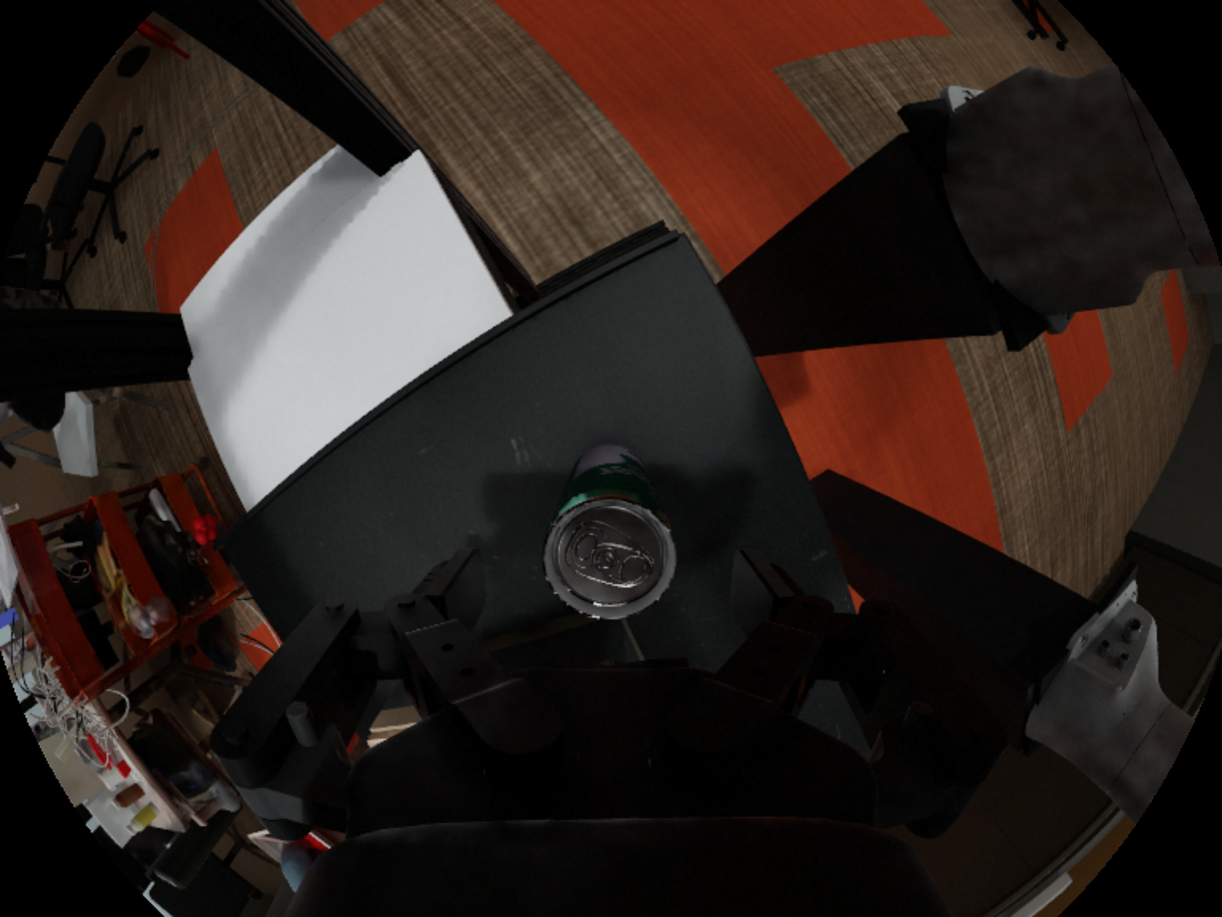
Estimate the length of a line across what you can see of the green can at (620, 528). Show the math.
Actual size ≈ 5.1 cm
Opposite edges: (542, 560), (665, 511)
Size in pixels = √((665 − 542)² + (560 − 511)²) = 132 px
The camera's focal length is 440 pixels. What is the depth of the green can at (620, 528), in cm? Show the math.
Depth = focal length × actual size ÷ size in pixels = 440 × 5.1 ÷ 132 = 17.0 cm
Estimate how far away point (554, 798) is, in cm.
4.8
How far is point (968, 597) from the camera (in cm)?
41.7
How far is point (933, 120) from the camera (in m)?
0.164
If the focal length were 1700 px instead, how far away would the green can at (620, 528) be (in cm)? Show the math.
Depth = focal length × actual size ÷ size in pixels = 1700 × 5.1 ÷ 132 = 65.7 cm
